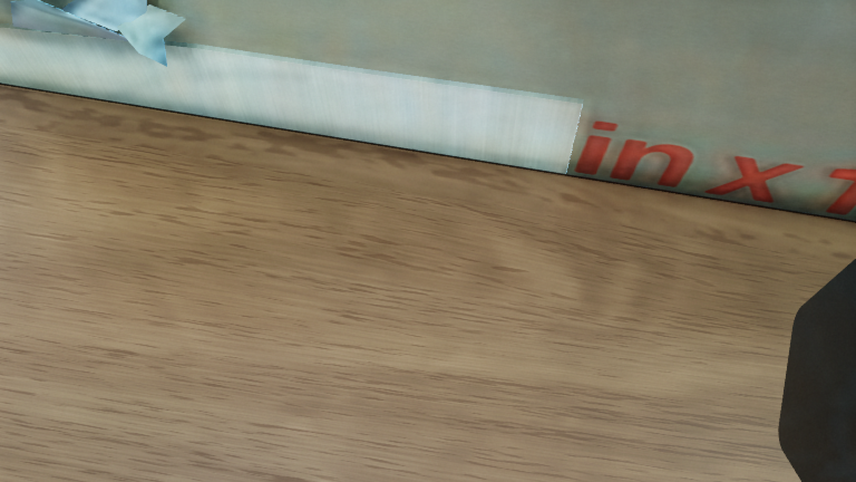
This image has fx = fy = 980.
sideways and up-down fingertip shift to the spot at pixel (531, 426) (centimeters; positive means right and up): 3, -11
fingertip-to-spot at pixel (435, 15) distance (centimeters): 19
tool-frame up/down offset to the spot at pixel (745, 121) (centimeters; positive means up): -3
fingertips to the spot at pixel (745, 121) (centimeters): 22
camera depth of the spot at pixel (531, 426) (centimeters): 27
